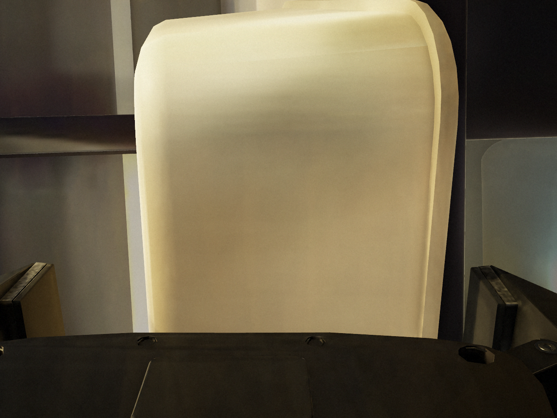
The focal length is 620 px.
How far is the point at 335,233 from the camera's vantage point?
0.15 m

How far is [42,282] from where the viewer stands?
151mm

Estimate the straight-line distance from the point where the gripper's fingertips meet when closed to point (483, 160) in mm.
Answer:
628

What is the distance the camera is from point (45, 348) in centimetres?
8.1

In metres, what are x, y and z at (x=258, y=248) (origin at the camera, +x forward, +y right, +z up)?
(0.151, -0.005, -0.010)

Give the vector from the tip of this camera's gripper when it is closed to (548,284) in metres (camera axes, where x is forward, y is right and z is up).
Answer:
(0.443, 0.277, -0.057)

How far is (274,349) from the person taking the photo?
0.08m

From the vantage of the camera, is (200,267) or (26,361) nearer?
(26,361)

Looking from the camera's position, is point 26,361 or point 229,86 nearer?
point 26,361

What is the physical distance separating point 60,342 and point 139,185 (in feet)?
0.24

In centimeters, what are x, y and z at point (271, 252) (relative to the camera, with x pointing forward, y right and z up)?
(15.2, -0.2, -1.1)

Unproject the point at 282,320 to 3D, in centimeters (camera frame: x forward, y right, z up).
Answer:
(15.8, 0.1, -2.8)

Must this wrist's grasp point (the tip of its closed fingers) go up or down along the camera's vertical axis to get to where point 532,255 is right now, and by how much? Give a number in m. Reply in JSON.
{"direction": "down", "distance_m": 0.030}

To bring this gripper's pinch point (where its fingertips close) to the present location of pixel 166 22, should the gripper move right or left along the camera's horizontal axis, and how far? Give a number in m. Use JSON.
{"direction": "left", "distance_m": 0.043}

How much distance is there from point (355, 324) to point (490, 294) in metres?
0.03

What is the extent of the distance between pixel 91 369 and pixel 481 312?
10.6cm

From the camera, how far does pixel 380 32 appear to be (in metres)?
0.15

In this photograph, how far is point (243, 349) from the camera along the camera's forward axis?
8.0 centimetres

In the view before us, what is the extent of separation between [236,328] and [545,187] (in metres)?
0.55

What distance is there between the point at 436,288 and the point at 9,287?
102 mm

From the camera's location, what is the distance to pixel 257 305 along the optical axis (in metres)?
0.16

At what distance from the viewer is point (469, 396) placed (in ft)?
0.23

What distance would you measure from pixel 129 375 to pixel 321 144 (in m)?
0.08

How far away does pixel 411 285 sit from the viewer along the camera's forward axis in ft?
0.52

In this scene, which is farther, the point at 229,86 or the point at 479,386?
the point at 229,86
